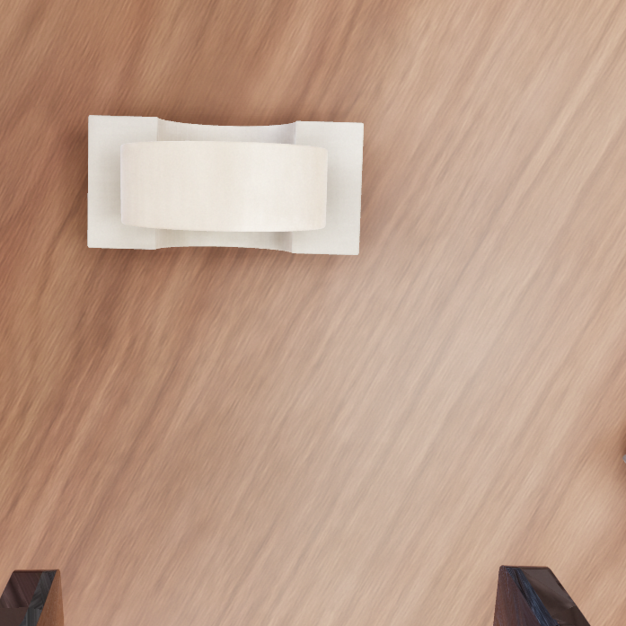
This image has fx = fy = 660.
From the fingertips, the distance to the pale wood ring comes to 0.072m.
To face the spot at (349, 392) head-on, the hand should translate 0.024m to the right and 0.005m up.
Along the tool axis, the spot at (349, 392) sits beyond the tool tip by 0.067m.
